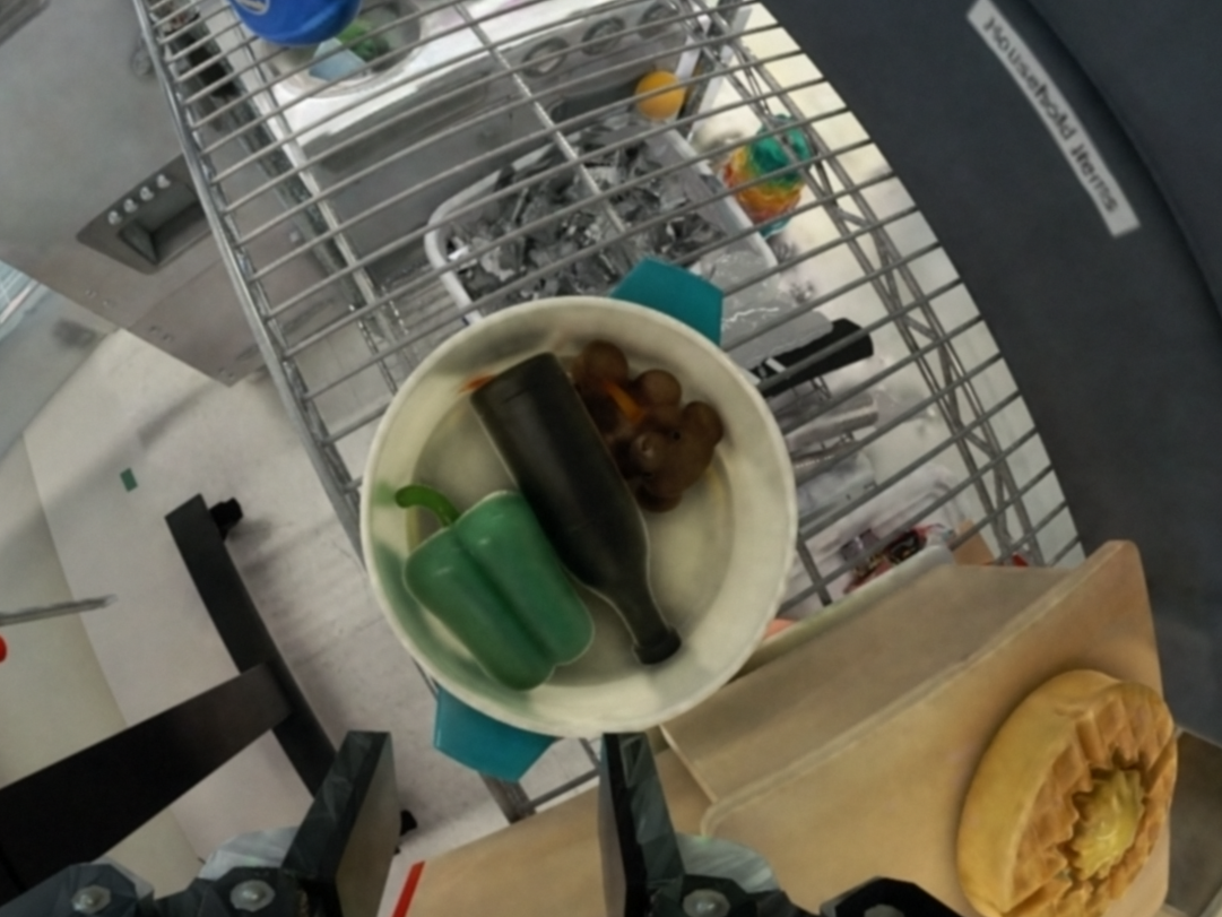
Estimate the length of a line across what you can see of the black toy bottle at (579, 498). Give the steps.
Physical span ≈ 10.9 cm
Edge pixels: (507, 368), (668, 658)
Span in pixels = √((668 − 507)² + (658 − 368)²) = 332 px
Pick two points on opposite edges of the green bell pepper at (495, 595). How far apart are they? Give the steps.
Physical span ≈ 6.9 cm
Edge pixels: (437, 490), (543, 682)
Span in pixels = √((543 − 437)² + (682 − 490)²) = 219 px
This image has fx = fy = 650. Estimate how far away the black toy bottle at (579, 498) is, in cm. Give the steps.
Distance from the camera = focal length × physical span / span in pixels = 650 × 10.9 / 332 = 21.3 cm
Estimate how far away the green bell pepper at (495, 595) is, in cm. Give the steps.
Distance from the camera = focal length × physical span / span in pixels = 650 × 6.9 / 219 = 20.5 cm
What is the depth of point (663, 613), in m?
0.230
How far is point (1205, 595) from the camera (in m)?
0.150
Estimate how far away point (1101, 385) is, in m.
0.173
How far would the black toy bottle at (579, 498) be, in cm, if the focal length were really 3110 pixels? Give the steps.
Distance from the camera = focal length × physical span / span in pixels = 3110 × 10.9 / 332 = 102.1 cm
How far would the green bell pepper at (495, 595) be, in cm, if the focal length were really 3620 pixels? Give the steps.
Distance from the camera = focal length × physical span / span in pixels = 3620 × 6.9 / 219 = 114.1 cm
